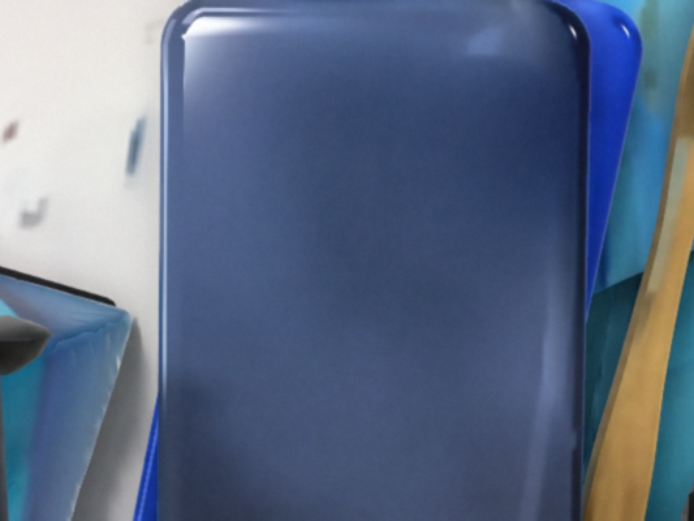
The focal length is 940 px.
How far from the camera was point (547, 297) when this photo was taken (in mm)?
164

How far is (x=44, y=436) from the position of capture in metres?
0.171

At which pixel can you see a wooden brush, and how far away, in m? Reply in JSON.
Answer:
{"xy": [629, 435], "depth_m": 0.181}

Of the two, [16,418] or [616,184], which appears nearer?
[16,418]

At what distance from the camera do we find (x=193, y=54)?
164 millimetres

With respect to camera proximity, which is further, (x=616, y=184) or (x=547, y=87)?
(x=616, y=184)

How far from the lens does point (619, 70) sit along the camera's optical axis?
17.3 centimetres

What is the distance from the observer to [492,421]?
16.5 cm

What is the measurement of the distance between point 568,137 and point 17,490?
0.115 m

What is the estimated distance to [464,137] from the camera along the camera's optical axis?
163 mm

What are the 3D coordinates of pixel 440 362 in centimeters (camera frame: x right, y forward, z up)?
(1.6, 16.5, -1.8)

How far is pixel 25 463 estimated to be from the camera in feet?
0.547

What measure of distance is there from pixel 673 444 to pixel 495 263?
0.213ft

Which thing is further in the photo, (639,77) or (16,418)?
(639,77)

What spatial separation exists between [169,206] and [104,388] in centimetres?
4.8

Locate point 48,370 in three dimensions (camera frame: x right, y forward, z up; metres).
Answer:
(-0.052, 0.165, -0.019)

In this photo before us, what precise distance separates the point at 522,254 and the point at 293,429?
5.1cm

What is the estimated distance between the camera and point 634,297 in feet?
0.638
